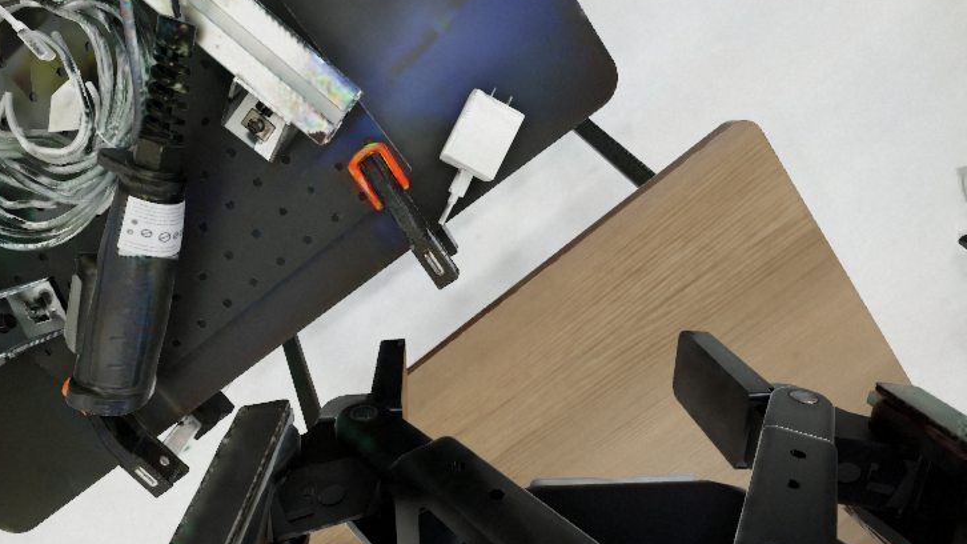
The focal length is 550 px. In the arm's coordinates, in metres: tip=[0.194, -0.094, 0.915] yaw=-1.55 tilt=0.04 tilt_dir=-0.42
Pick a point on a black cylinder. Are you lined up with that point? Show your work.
Black cylinder: at (129, 303)
Spot straight below the gripper: (432, 152)
Offset right in the image: about -0.213 m
Offset up in the image: about -0.041 m
Image right, in the arm's axes = (cos(yaw), sin(yaw)) = (cos(-1.55), sin(-1.55)) = (0.021, -1.000)
Image up, in the arm's axes = (-sin(yaw), cos(yaw)) = (1.000, 0.021)
Move = offset right * image right + offset up * image up = -0.213 * (0.021, -1.000) + (-0.041) * (1.000, 0.021) = (-0.045, 0.212) m
New position = tip + move = (0.194, -0.094) + (-0.045, 0.212) = (0.149, 0.118) m
Length of the move = sqrt((-0.045)^2 + 0.212^2) = 0.217 m
Lined up (within 0.02 m)? 0.217 >= 0.02, so no
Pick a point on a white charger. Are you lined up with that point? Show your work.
White charger: at (468, 143)
Spot straight below the gripper: (432, 152)
Offset right in the image: about -0.001 m
Offset up in the image: about 0.052 m
Image right, in the arm's axes = (cos(yaw), sin(yaw)) = (cos(-1.55), sin(-1.55)) = (0.021, -1.000)
Image up, in the arm's axes = (-sin(yaw), cos(yaw)) = (1.000, 0.021)
Move = offset right * image right + offset up * image up = -0.001 * (0.021, -1.000) + 0.052 * (1.000, 0.021) = (0.052, 0.002) m
New position = tip + move = (0.194, -0.094) + (0.052, 0.002) = (0.246, -0.092) m
Length of the move = sqrt(0.052^2 + 0.002^2) = 0.052 m
Lined up (within 0.02 m)? 0.052 >= 0.02, so no
